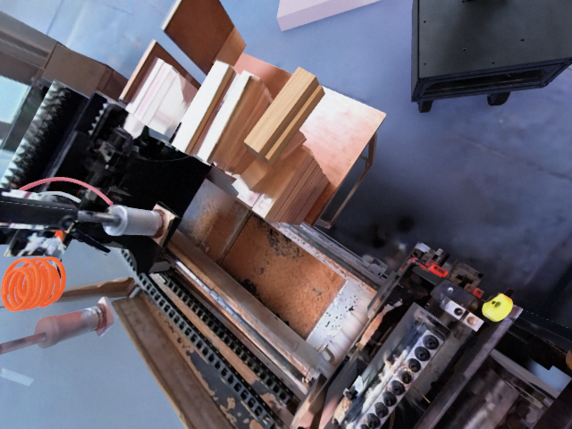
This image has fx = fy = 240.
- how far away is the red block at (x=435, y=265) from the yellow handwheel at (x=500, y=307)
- That's roughly 37.2 cm.
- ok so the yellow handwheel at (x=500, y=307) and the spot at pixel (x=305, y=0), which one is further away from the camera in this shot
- The spot at pixel (x=305, y=0) is the more distant one.
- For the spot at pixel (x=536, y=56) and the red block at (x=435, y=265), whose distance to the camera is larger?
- the spot at pixel (x=536, y=56)
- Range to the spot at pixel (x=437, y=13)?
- Roughly 101.8 cm from the viewpoint.
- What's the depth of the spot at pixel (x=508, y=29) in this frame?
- That's 92.7 cm.
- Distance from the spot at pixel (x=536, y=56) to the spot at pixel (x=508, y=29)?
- They're about 15.1 cm apart.
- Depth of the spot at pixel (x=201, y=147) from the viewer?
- The camera is 46.0 cm from the spot at pixel (x=201, y=147).
